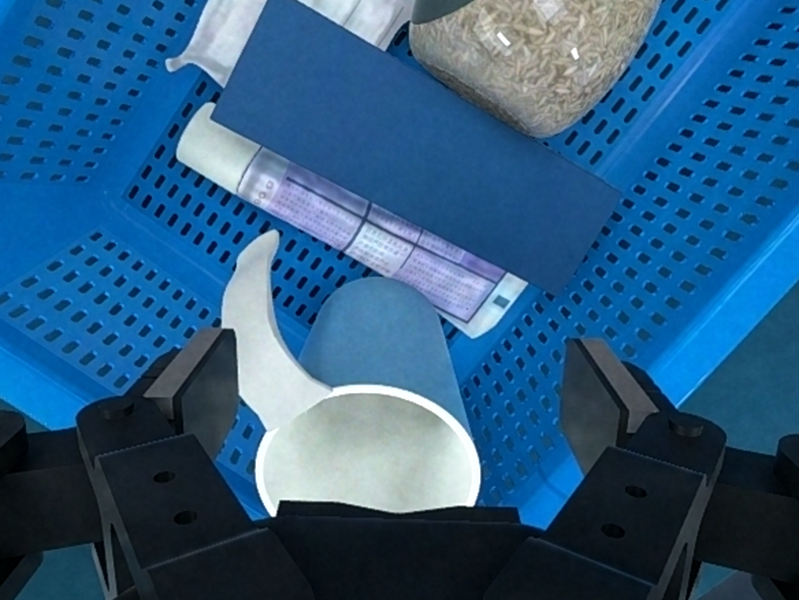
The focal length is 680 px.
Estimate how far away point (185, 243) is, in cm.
32.8
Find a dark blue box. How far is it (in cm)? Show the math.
Pixel: (346, 96)
Opposite edges: (241, 52), (590, 246)
Size in the image = √((590 - 241)² + (246 - 52)²) = 399 px
Physical size ≈ 16.1 cm
Depth = focal length · physical size / size in the image = 680 · 16.1 / 399 = 27.4 cm
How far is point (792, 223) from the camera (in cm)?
21.9
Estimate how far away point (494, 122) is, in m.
0.269
